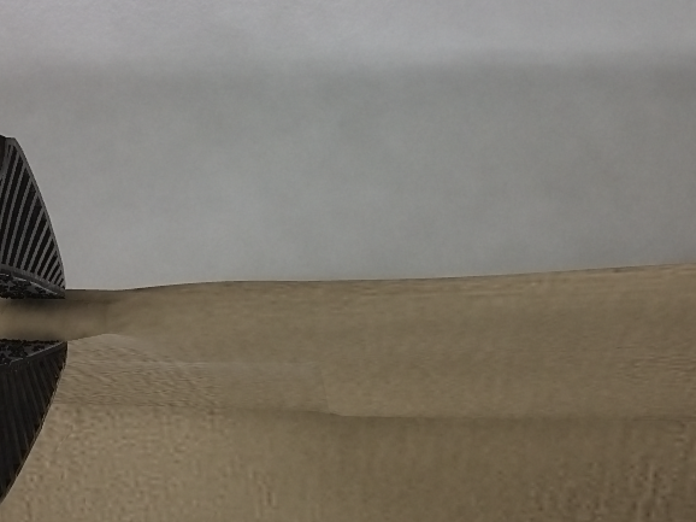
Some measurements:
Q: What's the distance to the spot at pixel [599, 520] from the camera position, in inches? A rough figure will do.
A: Somewhere near 11 inches.
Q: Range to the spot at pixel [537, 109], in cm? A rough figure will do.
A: It's 26 centimeters away.
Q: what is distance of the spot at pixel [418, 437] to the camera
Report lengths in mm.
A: About 274 millimeters.
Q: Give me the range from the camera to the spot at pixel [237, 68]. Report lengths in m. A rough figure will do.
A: It's 0.27 meters away.
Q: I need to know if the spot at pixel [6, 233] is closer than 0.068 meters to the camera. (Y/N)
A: N.
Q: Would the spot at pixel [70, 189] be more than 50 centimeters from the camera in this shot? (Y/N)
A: N.
